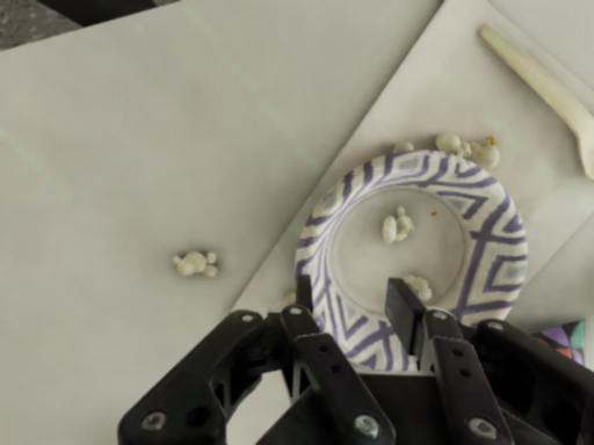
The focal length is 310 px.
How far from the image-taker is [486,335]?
114 millimetres

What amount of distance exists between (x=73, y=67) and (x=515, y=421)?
0.28 meters

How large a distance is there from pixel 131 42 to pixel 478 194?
0.24 metres

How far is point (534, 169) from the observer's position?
0.22 m

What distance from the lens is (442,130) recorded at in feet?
0.69

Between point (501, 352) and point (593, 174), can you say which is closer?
point (501, 352)

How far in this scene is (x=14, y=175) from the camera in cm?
21.4

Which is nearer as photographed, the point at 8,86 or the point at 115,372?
the point at 8,86

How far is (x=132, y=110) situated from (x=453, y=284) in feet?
0.85

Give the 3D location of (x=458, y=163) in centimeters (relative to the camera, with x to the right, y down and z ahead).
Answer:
(9.4, -3.4, 18.1)

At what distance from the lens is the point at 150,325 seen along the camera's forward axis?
0.804 feet

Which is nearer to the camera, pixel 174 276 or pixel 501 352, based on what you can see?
pixel 501 352

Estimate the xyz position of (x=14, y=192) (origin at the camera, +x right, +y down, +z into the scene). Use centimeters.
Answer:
(-19.7, -2.1, 21.7)

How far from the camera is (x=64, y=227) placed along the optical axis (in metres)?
0.22

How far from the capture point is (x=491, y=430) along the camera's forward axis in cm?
6.8

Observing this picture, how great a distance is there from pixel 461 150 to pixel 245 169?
0.14m

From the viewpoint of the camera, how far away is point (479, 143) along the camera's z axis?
0.21 m
